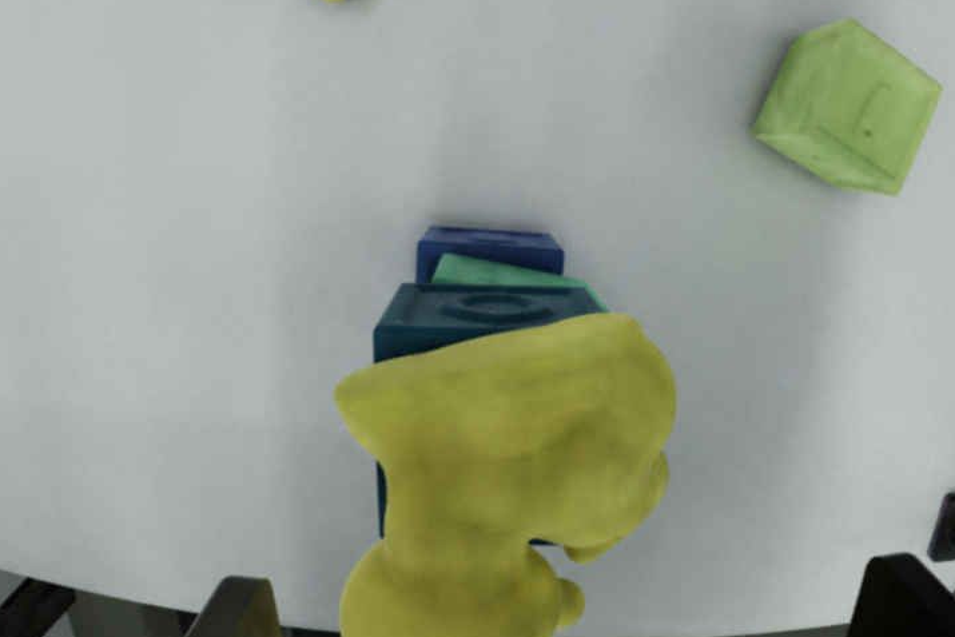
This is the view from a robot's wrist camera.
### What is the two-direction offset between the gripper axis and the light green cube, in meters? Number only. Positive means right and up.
(0.125, 0.099)

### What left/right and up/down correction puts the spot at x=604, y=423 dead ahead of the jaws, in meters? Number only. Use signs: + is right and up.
(0.008, 0.014)

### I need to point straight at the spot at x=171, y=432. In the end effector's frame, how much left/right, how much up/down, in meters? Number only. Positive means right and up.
(-0.178, -0.068)

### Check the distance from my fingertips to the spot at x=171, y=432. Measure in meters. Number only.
0.286

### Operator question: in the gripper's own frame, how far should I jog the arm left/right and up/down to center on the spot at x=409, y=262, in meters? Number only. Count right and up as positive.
(-0.051, 0.017)

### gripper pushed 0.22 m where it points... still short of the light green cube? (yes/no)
No.

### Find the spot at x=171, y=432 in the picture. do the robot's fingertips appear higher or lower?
Lower.

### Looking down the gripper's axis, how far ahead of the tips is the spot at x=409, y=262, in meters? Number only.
0.215

